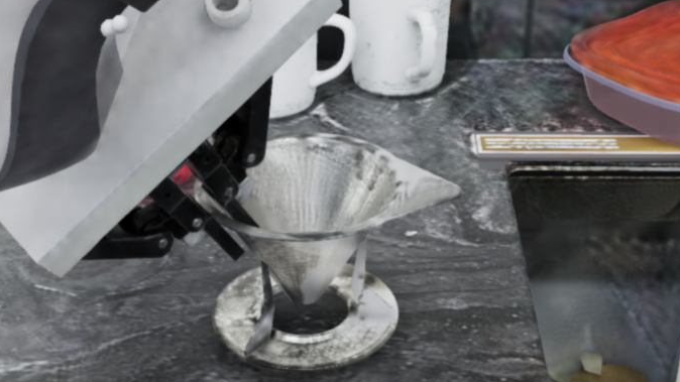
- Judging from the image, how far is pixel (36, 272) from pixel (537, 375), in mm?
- 305mm.
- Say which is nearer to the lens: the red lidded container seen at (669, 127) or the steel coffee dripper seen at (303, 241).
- The steel coffee dripper.
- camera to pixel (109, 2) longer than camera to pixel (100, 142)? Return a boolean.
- False
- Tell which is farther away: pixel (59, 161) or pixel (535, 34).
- Pixel (535, 34).
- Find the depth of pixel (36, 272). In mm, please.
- 644mm.
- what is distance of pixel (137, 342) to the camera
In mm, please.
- 584mm.
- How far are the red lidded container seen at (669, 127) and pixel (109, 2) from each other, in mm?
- 637mm.
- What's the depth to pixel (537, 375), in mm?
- 560mm.
